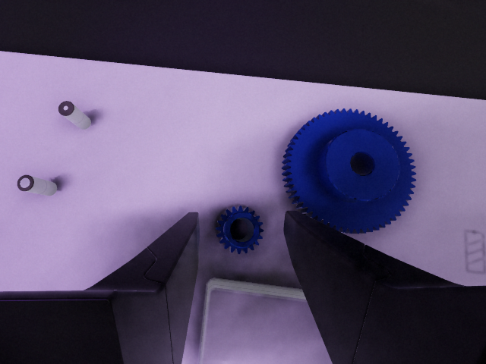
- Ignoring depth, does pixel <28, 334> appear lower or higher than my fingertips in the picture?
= Lower.
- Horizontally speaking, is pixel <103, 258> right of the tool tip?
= No.
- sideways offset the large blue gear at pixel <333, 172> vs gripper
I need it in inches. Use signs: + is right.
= 1.7
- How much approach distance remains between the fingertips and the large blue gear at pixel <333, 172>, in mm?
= 17
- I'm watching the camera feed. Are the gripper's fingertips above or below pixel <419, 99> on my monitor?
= Below.
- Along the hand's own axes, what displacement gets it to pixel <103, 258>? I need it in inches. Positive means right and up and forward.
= (-2.6, -1.1, 0.6)
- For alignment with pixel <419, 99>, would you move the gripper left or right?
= right
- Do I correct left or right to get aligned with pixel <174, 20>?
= left
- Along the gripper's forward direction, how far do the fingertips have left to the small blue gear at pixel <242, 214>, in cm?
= 0.7
